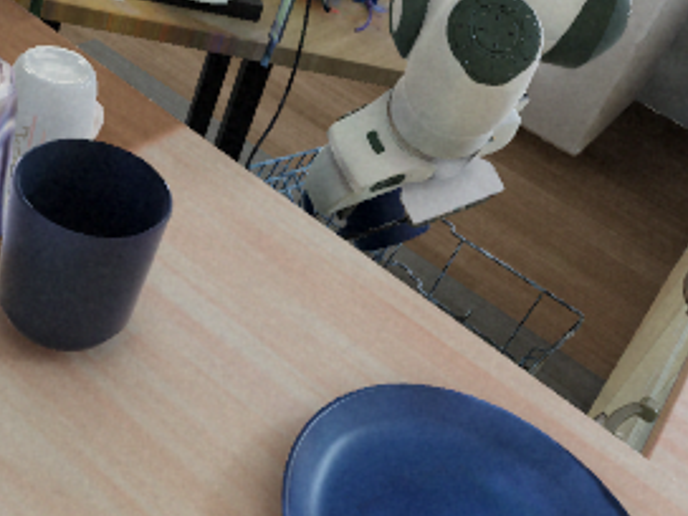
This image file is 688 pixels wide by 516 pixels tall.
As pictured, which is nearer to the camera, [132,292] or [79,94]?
[132,292]

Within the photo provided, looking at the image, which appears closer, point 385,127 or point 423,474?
point 423,474

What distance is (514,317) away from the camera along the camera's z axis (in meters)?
2.344

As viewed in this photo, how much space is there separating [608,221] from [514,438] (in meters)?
2.314

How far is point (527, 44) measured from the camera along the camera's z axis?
727mm

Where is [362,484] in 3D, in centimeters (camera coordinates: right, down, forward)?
(0.8, 12.0, 55.1)

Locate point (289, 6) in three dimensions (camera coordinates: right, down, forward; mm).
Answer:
(-66, -309, 1212)

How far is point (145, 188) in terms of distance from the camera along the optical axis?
0.554 metres

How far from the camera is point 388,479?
22.09 inches

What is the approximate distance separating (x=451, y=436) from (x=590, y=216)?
2.307 meters

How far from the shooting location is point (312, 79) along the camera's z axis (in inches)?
113.14

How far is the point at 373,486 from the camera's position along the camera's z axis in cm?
55.3

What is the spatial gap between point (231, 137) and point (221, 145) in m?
0.022

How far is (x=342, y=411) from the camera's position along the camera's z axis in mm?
567

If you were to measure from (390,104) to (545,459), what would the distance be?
0.341 meters

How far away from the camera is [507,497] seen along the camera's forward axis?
58.5 centimetres
